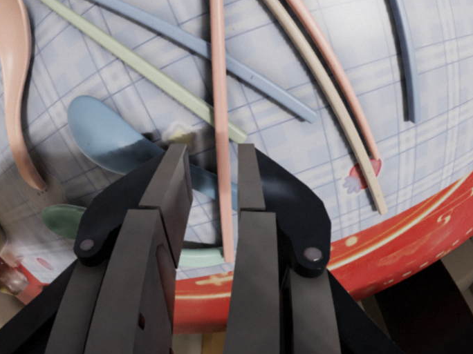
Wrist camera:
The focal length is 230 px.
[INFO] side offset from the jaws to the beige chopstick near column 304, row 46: Right: 0.042 m.
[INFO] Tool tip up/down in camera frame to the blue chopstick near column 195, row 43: Up.
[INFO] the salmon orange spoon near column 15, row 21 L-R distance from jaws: Left: 0.128 m.
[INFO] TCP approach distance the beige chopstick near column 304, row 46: 0.033 m.
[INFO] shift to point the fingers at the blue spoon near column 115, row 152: Left: 0.052 m, up: 0.000 m.
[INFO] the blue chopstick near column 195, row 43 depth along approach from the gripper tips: 0.032 m.
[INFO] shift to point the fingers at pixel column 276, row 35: Right: 0.029 m, up: 0.054 m.
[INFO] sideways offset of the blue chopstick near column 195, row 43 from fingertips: Left: 0.009 m.
